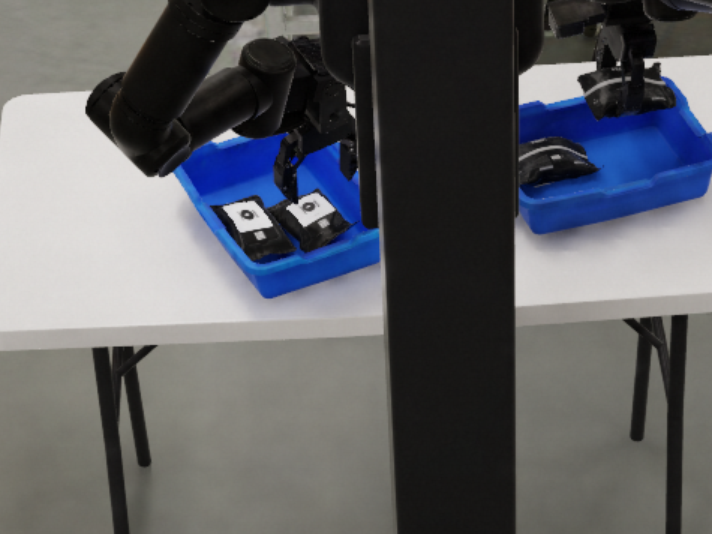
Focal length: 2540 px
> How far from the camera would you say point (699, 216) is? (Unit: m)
About 3.68 m.
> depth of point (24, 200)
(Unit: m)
Somewhere near 3.78 m.
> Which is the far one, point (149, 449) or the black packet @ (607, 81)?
The more distant is point (149, 449).
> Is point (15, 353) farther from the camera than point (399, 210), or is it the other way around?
My answer is point (15, 353).
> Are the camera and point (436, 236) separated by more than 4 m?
no
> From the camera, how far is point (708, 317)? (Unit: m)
Roughly 4.69 m from the viewpoint.
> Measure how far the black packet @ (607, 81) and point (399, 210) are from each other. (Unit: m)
approx 0.93 m
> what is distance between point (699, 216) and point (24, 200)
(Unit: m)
I'd say 0.99 m.
